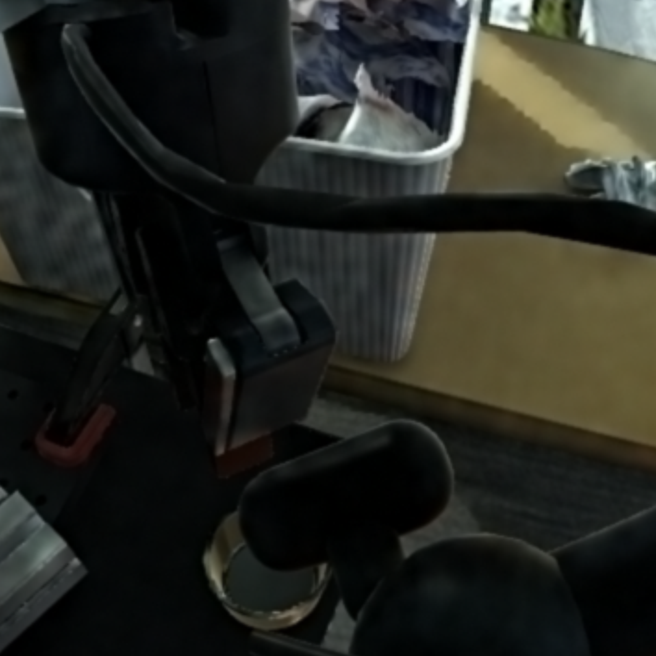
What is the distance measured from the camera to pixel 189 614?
0.326 metres

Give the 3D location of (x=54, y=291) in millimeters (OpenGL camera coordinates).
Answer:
(-181, 25, -466)

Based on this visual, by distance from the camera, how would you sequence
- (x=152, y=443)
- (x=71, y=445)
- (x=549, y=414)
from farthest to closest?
(x=549, y=414), (x=152, y=443), (x=71, y=445)

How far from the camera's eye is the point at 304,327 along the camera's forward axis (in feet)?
0.580

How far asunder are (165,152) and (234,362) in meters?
0.076

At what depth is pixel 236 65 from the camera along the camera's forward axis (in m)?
0.159

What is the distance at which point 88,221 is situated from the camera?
397 mm

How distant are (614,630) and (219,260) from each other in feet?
0.410

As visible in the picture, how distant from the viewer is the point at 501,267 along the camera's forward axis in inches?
19.24

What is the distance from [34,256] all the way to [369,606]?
1.292 feet

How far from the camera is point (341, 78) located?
446 millimetres

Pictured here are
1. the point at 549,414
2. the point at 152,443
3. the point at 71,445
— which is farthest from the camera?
the point at 549,414

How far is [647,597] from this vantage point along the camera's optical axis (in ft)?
0.323

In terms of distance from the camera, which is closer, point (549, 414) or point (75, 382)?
point (75, 382)

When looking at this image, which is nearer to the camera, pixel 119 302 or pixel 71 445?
pixel 71 445

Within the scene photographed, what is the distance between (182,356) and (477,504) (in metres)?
1.055

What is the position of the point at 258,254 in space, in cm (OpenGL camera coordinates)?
(-1.8, 1.9, -18.6)

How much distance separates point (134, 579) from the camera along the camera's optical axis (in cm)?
33.5

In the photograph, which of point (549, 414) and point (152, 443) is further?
point (549, 414)

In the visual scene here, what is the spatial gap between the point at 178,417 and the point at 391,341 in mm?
127

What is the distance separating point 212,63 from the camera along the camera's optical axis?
0.508 ft

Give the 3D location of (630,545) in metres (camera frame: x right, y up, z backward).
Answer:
(0.048, -0.033, -0.105)
